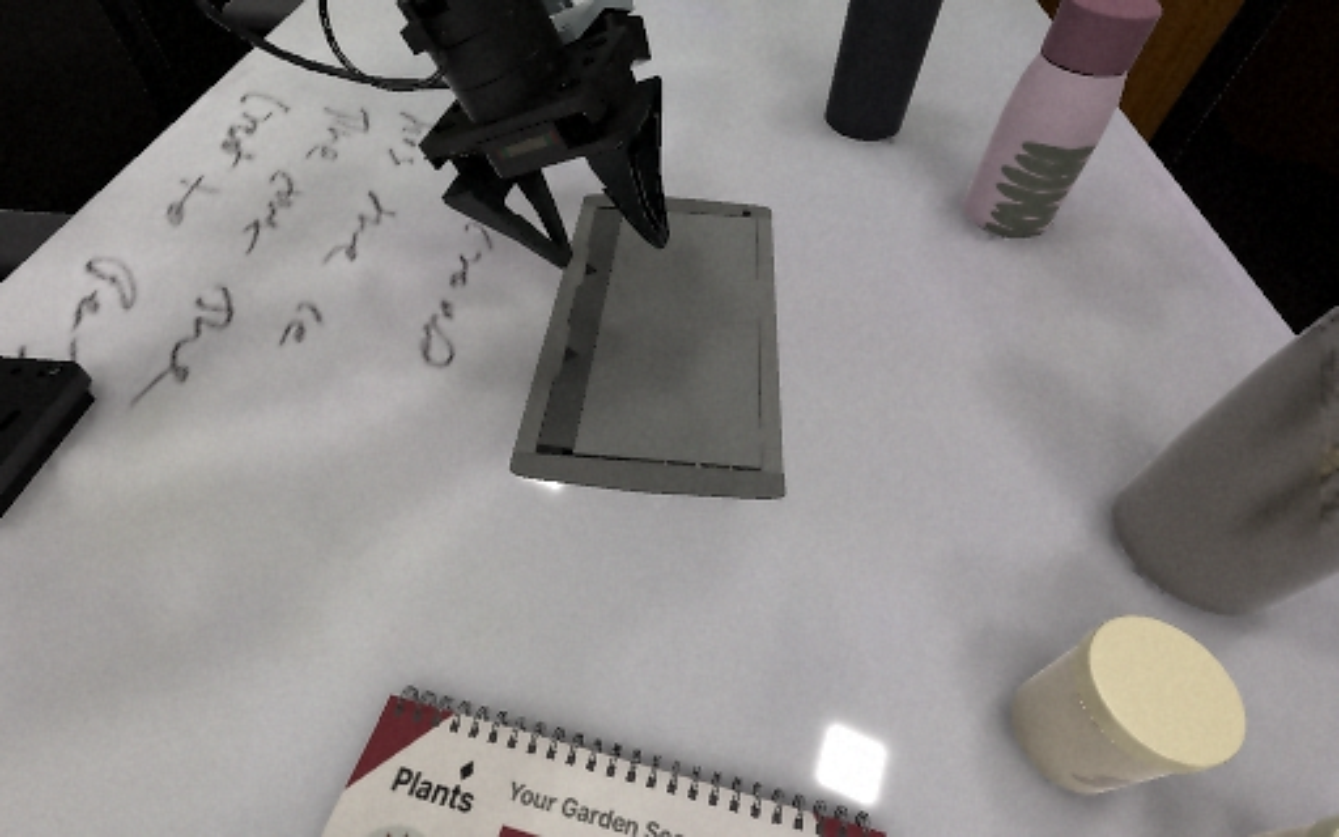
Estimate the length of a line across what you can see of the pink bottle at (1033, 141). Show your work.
Actual size ≈ 7.0 cm
Edges: (996, 123), (1085, 167)
Size in pixels = sqrt((1085 - 996)^2 + (167 - 123)^2) = 99 px
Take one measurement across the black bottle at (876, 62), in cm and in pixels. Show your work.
Actual size ≈ 7.0 cm
Edges: (839, 50), (917, 76)
Size in pixels = sqrt((917 - 839)^2 + (76 - 50)^2) = 82 px
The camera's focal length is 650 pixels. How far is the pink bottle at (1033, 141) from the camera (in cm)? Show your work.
Distance = focal length * actual size / size in pixels = 650 * 7.0 / 99 = 46.0 cm
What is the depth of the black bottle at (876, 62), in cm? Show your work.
Distance = focal length * actual size / size in pixels = 650 * 7.0 / 82 = 55.5 cm
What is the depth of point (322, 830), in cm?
25.4
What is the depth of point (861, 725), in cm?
28.6
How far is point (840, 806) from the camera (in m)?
0.26
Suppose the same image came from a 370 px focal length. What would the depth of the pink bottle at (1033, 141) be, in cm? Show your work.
Distance = focal length * actual size / size in pixels = 370 * 7.0 / 99 = 26.2 cm
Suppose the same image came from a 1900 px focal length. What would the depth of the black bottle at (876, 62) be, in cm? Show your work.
Distance = focal length * actual size / size in pixels = 1900 * 7.0 / 82 = 162.2 cm
